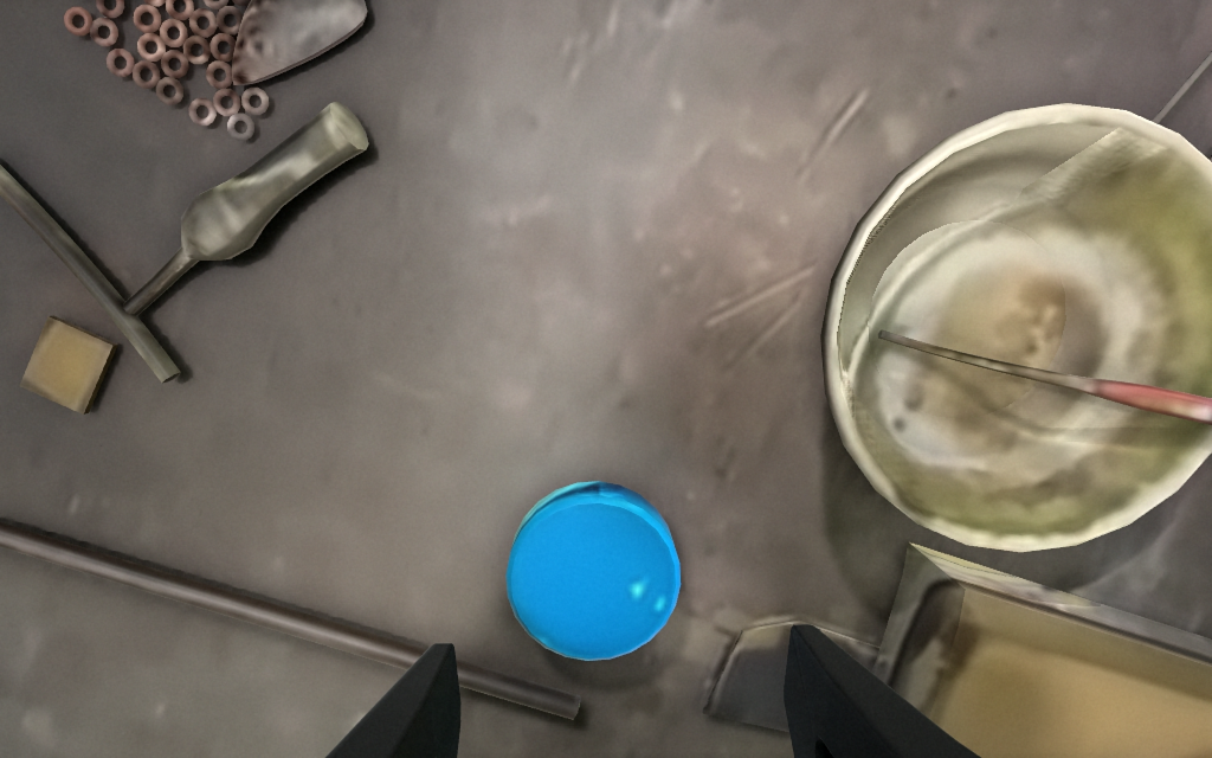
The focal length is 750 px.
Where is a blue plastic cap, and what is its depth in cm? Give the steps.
Pixel: (560, 589)
Edge pixels: (563, 488), (619, 655)
Apparent span = sqrt((619 - 563)**2 + (655 - 488)**2) = 176 px
Real span ~ 3.2 cm
Depth = focal length * real span / apparent span = 750 * 3.2 / 176 = 13.6 cm
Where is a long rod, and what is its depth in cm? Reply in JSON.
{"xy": [309, 628], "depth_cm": 14.2}
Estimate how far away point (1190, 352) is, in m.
0.12
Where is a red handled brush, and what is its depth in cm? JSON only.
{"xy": [1139, 391], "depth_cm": 11.8}
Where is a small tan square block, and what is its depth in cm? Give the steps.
Pixel: (66, 366)
Edge pixels: (52, 401), (83, 329)
Apparent span = sqrt((83 - 52)**2 + (401 - 329)**2) = 78 px
Real span ~ 1.5 cm
Depth = focal length * real span / apparent span = 750 * 1.5 / 78 = 14.4 cm
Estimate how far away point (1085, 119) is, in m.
0.11
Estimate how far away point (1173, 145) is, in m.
0.11
